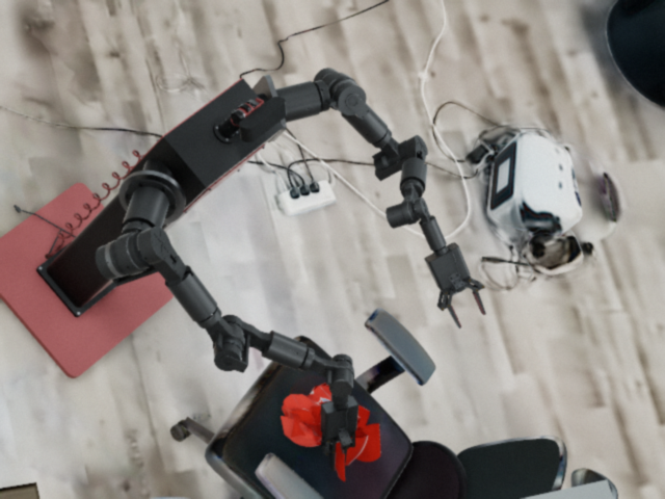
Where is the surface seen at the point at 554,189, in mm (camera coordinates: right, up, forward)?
(797, 215, 5677)

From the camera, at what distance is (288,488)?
4.12 m

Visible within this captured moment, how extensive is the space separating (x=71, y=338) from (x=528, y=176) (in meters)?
1.84

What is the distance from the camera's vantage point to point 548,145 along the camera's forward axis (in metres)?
5.75

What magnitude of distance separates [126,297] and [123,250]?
115.7cm

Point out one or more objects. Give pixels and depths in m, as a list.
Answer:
- white boxy equipment [539, 165]: 5.700 m
- white power strip [310, 195]: 5.365 m

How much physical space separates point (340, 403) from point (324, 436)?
118mm

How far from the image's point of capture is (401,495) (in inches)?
180.61

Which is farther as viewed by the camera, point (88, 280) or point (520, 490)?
point (88, 280)

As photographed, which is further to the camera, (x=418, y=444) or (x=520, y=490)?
(x=418, y=444)

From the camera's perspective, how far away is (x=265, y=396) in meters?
4.45

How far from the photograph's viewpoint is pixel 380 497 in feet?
14.81

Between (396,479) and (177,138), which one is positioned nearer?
(177,138)

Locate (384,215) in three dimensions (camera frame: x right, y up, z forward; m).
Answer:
(0.184, 0.118, 5.526)

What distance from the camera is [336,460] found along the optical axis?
14.019ft

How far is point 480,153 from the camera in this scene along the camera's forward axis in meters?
5.83

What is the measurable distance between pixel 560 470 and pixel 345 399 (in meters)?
0.63

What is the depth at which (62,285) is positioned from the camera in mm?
4728
